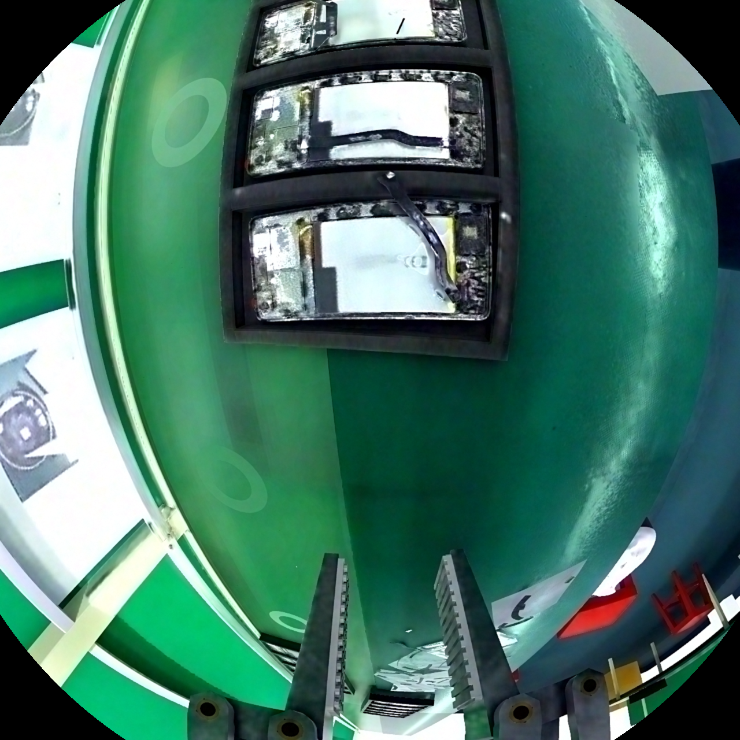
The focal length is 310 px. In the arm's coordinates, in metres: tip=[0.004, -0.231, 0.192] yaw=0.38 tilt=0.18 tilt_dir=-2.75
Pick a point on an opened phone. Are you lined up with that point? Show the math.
Opened phone: at (326, 274)
Where the gripper would land: (415, 406)
Error right in the picture ≈ -0.059 m
Error up in the picture ≈ 0.096 m
Picture right, in the arm's axes = (cos(yaw), sin(yaw)) = (cos(0.38), sin(0.38)) = (0.929, 0.371)
Picture up, in the arm's axes = (-sin(yaw), cos(yaw)) = (-0.371, 0.929)
Move = error right * picture right + error up * picture up = -0.059 * (0.929, 0.371) + 0.096 * (-0.371, 0.929) = (-0.090, 0.067) m
Goal = tip + move = (0.004, -0.231) + (-0.090, 0.067) = (-0.086, -0.164) m
Distance to move = sqrt((-0.090)^2 + 0.067^2) = 0.112 m
Lined up (within 0.02 m)? 0.112 >= 0.02, so no
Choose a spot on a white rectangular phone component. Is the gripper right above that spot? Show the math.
White rectangular phone component: at (387, 104)
Where the gripper would land: (415, 406)
Error right in the picture ≈ -0.020 m
Error up in the picture ≈ 0.211 m
Picture right, in the arm's axes = (cos(yaw), sin(yaw)) = (cos(0.38), sin(0.38)) = (0.929, 0.371)
Picture up, in the arm's axes = (-sin(yaw), cos(yaw)) = (-0.371, 0.929)
Move = error right * picture right + error up * picture up = -0.020 * (0.929, 0.371) + 0.211 * (-0.371, 0.929) = (-0.097, 0.189) m
Goal = tip + move = (0.004, -0.231) + (-0.097, 0.189) = (-0.093, -0.042) m
Distance to move = sqrt((-0.097)^2 + 0.189^2) = 0.212 m
Lined up (within 0.02 m)? 0.212 >= 0.02, so no
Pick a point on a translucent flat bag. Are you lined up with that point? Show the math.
Translucent flat bag: at (538, 597)
Where the gripper would land: (415, 406)
Error right in the picture ≈ 0.193 m
Error up in the picture ≈ -0.280 m
Picture right, in the arm's axes = (cos(yaw), sin(yaw)) = (cos(0.38), sin(0.38)) = (0.929, 0.371)
Picture up, in the arm's axes = (-sin(yaw), cos(yaw)) = (-0.371, 0.929)
Move = error right * picture right + error up * picture up = 0.193 * (0.929, 0.371) + (-0.280) * (-0.371, 0.929) = (0.283, -0.189) m
Goal = tip + move = (0.004, -0.231) + (0.283, -0.189) = (0.287, -0.420) m
Distance to move = sqrt(0.283^2 + (-0.189)^2) = 0.340 m
Lined up (within 0.02 m)? 0.340 >= 0.02, so no
